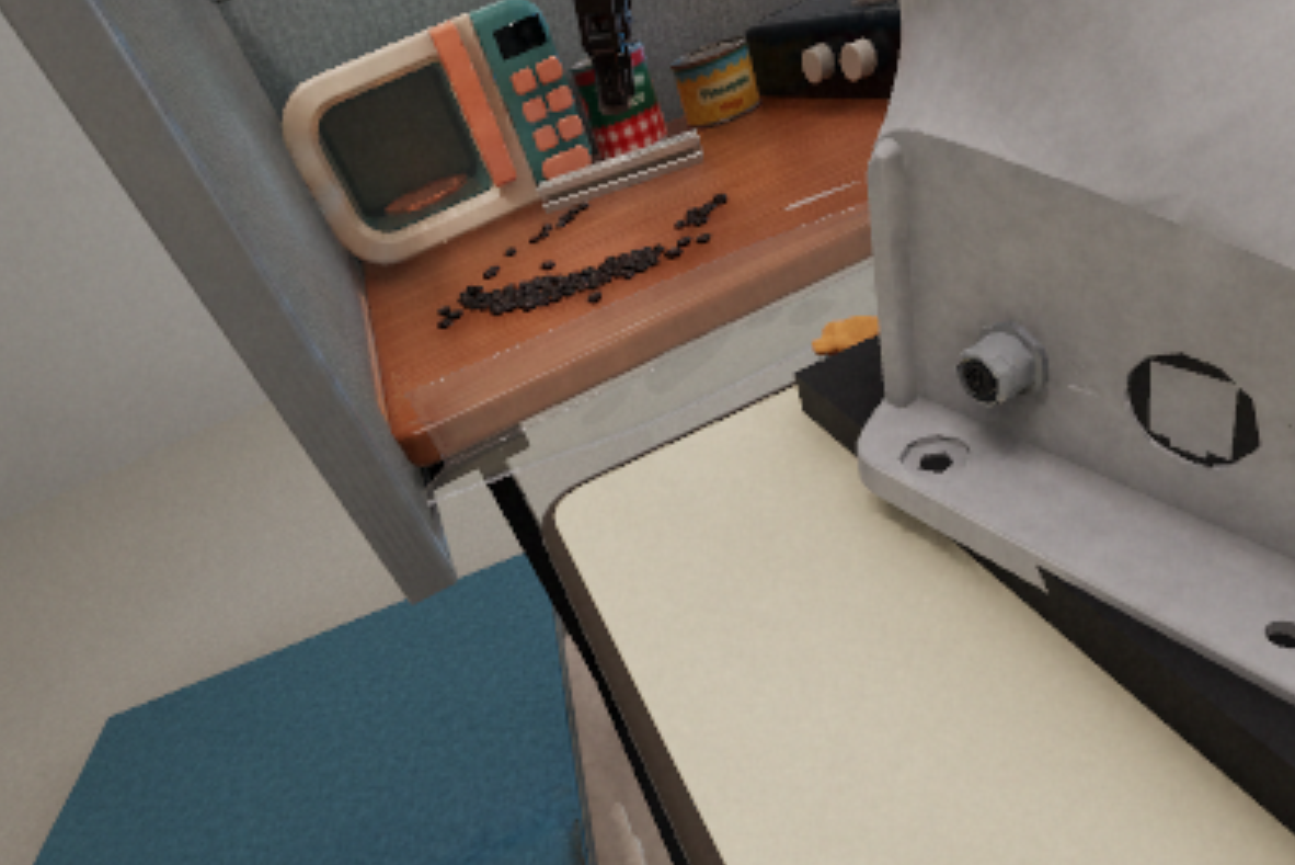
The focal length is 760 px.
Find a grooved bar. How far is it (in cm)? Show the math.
Location: (655, 159)
Opposite edges: (543, 198), (699, 145)
Apparent size = √((699 − 543)² + (198 − 145)²) = 165 px
Actual size ≈ 13.1 cm
Depth = focal length × actual size ÷ apparent size = 760 × 13.1 ÷ 165 = 60.3 cm
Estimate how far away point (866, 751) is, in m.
0.159
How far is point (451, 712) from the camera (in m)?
1.156
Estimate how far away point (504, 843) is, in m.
0.947
